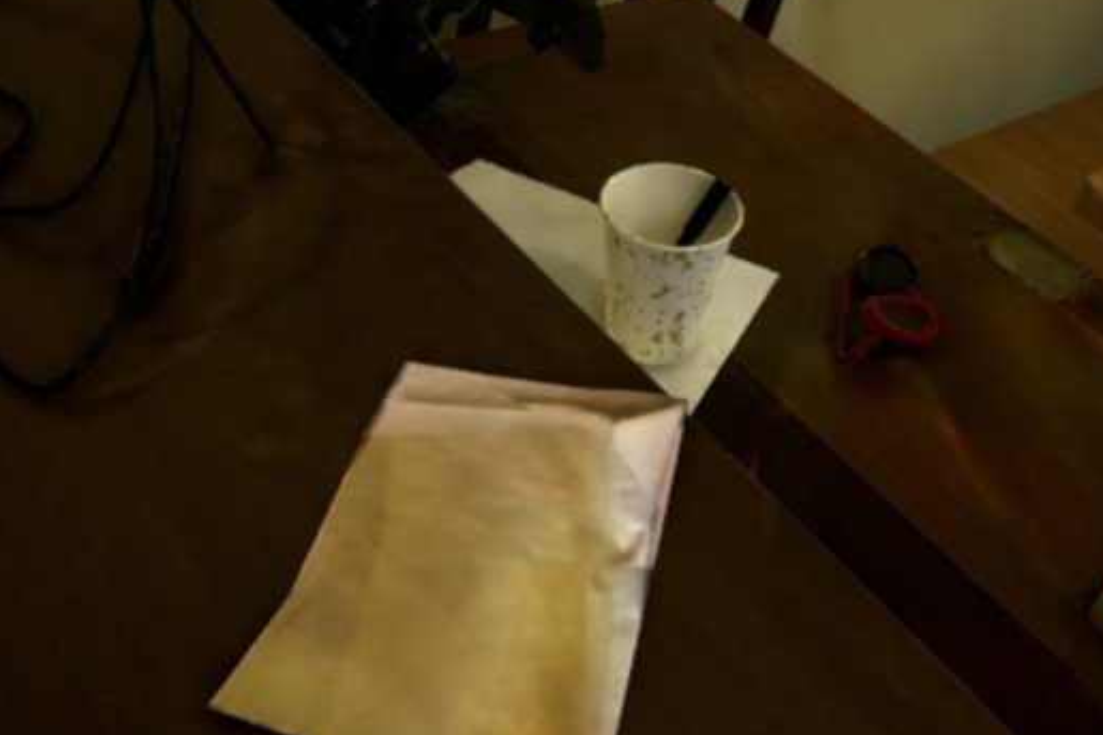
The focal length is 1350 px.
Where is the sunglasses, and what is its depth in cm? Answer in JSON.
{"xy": [879, 262], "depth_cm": 98.3}
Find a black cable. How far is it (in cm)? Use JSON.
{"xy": [155, 245], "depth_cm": 52.3}
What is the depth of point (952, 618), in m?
0.763
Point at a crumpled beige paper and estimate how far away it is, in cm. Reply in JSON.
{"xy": [512, 601], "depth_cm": 42.7}
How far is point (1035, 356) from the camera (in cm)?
93.9
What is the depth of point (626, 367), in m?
0.515
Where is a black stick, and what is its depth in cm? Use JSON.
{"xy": [699, 223], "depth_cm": 84.2}
